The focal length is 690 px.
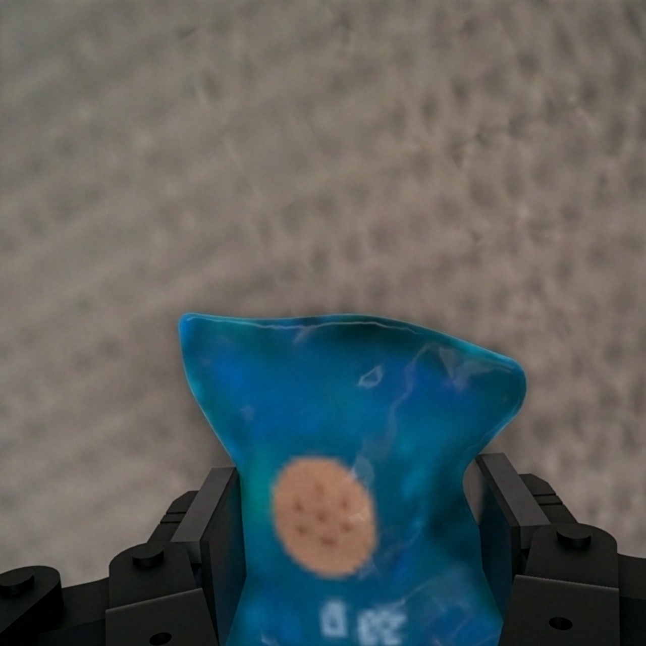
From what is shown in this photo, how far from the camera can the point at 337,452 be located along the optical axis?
0.13m

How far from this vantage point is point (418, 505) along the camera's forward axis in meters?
0.14

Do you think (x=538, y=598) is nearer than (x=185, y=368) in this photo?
Yes

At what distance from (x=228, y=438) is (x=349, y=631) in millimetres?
46

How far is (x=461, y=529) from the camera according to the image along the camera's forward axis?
0.14 m

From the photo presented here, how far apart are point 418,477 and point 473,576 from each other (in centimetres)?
2.5

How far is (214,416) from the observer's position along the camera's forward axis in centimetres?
14.2

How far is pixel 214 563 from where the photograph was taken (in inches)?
4.63

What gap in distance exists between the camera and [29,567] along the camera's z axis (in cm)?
10.8

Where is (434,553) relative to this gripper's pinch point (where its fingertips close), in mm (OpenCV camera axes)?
(14, 6, -10)

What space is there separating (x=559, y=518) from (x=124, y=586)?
0.244ft

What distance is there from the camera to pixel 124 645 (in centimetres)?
7.8

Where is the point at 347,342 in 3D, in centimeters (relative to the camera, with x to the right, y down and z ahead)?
(0.5, 0.4, 13.8)

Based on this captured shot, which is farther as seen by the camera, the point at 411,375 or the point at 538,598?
the point at 411,375

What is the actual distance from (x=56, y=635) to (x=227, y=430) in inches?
2.03

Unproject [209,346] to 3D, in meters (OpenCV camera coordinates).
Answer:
(-0.023, 0.005, 0.141)

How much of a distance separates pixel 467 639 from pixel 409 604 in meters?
0.02

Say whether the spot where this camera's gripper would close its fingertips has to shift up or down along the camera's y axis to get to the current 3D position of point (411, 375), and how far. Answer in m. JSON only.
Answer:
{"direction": "up", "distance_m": 0.030}

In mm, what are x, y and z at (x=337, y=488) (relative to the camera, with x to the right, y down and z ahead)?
(3, 32, 133)

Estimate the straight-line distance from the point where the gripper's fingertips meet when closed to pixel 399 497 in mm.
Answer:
17

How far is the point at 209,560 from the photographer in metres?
0.12

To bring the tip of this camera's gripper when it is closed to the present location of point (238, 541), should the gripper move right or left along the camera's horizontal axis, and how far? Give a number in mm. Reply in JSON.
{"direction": "left", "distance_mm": 25}

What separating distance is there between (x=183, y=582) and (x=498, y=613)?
74mm

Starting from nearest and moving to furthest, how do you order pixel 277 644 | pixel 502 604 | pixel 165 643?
pixel 165 643 → pixel 502 604 → pixel 277 644

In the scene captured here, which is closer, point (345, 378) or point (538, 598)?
point (538, 598)

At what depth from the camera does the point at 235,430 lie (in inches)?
5.55

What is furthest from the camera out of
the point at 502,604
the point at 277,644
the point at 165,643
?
the point at 277,644
